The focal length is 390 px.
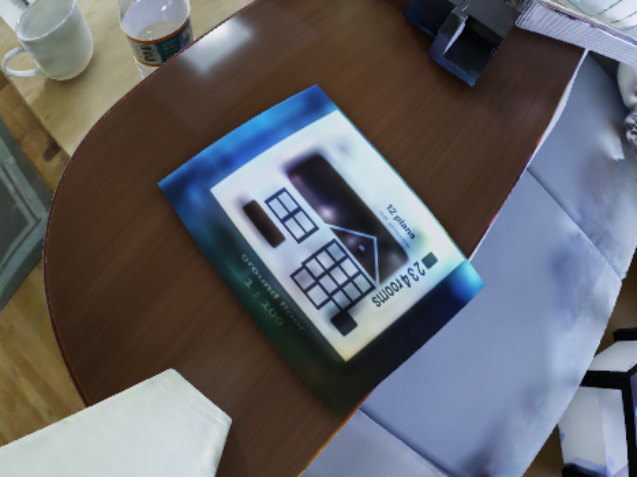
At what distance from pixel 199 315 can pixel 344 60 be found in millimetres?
208

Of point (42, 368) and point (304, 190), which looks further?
point (42, 368)

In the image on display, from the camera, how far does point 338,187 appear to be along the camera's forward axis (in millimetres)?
242

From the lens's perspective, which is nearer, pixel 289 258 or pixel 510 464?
pixel 289 258

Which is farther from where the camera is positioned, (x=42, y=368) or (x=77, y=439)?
(x=42, y=368)

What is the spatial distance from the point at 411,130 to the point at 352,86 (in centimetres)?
5.3

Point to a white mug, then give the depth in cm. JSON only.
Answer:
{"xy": [62, 53], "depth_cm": 34.2}

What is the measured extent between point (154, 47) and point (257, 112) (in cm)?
13.5

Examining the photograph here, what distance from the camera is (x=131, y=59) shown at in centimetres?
41.8

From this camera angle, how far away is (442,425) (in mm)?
827

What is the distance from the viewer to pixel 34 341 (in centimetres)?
111.4

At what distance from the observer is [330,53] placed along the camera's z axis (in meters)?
0.270

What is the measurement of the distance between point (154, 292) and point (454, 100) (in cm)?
25.7

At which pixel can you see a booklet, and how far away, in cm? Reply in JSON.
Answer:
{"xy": [296, 175], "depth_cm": 24.0}

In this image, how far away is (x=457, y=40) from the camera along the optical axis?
0.911ft

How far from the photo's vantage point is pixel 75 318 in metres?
0.203

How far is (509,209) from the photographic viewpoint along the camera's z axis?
3.226 feet

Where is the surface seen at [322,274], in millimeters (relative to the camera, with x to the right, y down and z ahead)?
(2, 21, 228)

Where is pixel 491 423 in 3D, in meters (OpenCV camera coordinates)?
(0.441, 0.478, 0.843)
